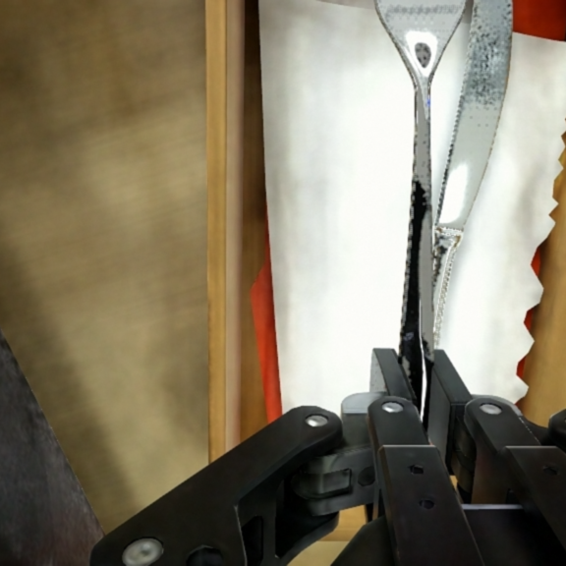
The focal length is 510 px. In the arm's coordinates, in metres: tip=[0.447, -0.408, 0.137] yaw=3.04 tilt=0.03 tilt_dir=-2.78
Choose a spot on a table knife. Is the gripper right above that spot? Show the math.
Table knife: at (493, 69)
Spot straight below the gripper: (372, 305)
Offset right in the picture ≈ 0.045 m
Offset up in the picture ≈ 0.106 m
Picture right, in the arm's axes = (cos(yaw), sin(yaw)) = (cos(3.04), sin(3.04)) = (-0.995, 0.101)
Picture up, in the arm's axes = (-sin(yaw), cos(yaw)) = (-0.101, -0.995)
Move = offset right × picture right + offset up × picture up = 0.045 × (-0.995, 0.101) + 0.106 × (-0.101, -0.995) = (-0.055, -0.101) m
New position = tip + move = (0.447, -0.408) + (-0.055, -0.101) = (0.392, -0.509) m
Length of the move = √((-0.055)² + (-0.101)²) = 0.115 m
Lined up (within 0.02 m)? 0.115 ≥ 0.02, so no
